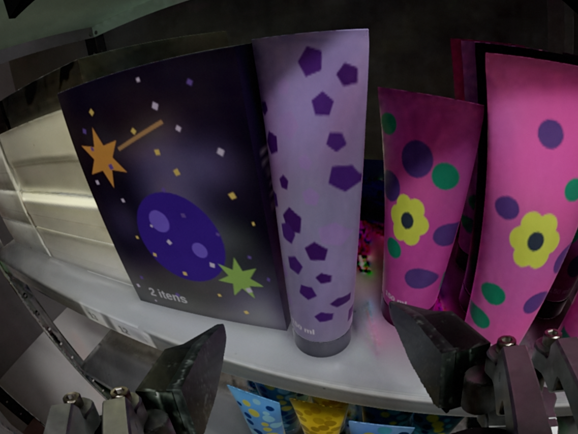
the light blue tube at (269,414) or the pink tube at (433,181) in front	pink tube
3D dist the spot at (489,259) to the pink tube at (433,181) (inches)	2.3
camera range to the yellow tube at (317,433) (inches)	15.6
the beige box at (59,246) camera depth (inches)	14.7
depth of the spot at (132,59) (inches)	11.4
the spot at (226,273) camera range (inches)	9.9
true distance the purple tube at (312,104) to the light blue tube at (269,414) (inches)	15.1
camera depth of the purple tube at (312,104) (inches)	6.2
